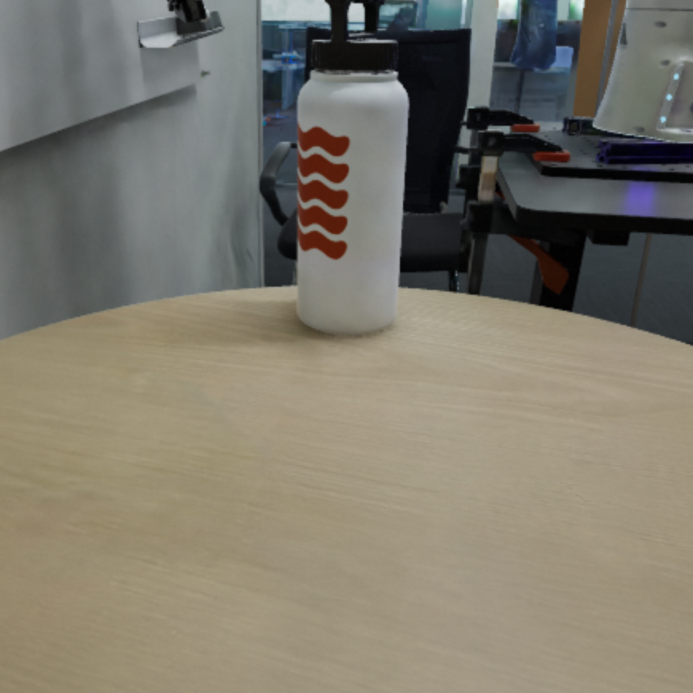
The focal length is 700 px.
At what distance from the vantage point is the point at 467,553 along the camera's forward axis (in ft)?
1.23

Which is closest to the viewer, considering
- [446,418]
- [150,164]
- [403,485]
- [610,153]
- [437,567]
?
[437,567]

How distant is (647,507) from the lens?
41.4 centimetres

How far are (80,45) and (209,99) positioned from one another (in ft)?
2.46

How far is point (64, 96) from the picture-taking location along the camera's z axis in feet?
2.50

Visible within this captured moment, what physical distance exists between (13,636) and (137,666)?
0.196 feet

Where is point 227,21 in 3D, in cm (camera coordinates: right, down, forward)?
(-29.3, -79.8, 162.5)

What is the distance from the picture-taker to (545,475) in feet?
1.43

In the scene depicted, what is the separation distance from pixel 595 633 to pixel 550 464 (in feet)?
0.41

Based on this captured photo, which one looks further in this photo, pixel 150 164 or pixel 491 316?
pixel 150 164

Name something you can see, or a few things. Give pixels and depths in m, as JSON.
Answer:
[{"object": "white water bottle", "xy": [335, 112], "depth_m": 0.517}, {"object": "black bottle lid", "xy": [371, 58], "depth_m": 0.510}]

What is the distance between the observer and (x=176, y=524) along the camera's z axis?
382 millimetres

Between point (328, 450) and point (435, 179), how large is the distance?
1.65 meters

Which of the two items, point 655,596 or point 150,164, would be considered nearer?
point 655,596

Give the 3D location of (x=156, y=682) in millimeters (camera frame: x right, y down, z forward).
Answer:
(-78, 136, 298)

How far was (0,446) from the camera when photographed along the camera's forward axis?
1.435ft

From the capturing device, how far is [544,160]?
2.637ft

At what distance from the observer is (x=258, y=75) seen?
2.07m
